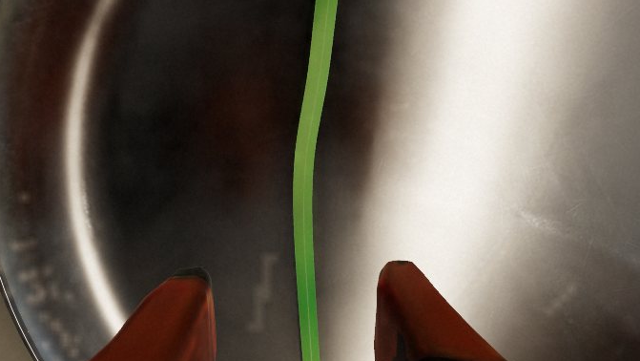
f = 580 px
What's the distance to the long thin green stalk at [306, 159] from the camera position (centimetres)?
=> 13.9
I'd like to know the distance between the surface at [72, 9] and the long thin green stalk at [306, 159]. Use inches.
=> 2.4
